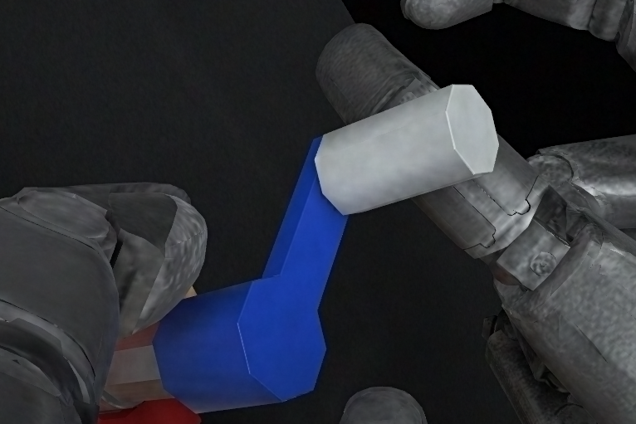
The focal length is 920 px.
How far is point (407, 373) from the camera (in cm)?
46.2
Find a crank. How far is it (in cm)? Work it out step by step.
Pixel: (249, 353)
Endpoints: (190, 409), (465, 84)
Size in the image = √((465 − 190)² + (409 − 84)²) = 426 px
True size ≈ 6.6 cm
Distance from the camera = focal length × true size / size in the image = 920 × 6.6 / 426 = 14.3 cm
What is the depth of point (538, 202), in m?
0.168
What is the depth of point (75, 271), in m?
0.095
